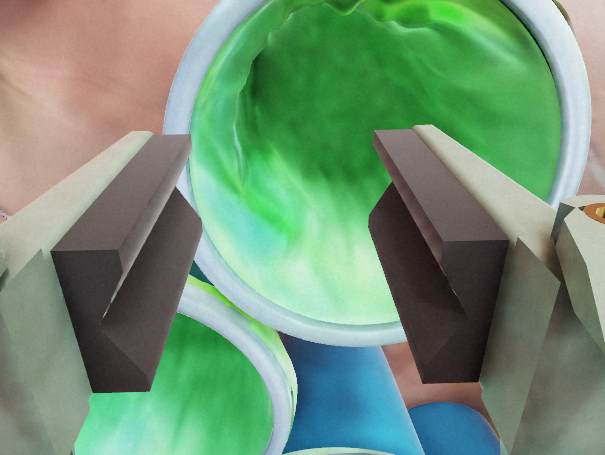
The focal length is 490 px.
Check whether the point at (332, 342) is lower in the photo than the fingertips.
Yes
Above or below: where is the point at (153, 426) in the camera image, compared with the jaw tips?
Below
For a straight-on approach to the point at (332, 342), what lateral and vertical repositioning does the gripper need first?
3.3 centimeters to the right and 19.4 centimeters down
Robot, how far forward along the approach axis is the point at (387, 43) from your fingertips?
Approximately 43.7 centimeters
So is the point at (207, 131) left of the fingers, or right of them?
Left
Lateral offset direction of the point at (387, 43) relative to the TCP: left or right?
Right
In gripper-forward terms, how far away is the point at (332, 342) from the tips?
Approximately 19.2 centimeters
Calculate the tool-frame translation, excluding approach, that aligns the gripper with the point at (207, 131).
5.2 centimeters to the left and 4.8 centimeters down
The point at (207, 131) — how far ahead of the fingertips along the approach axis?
Approximately 23.1 centimeters
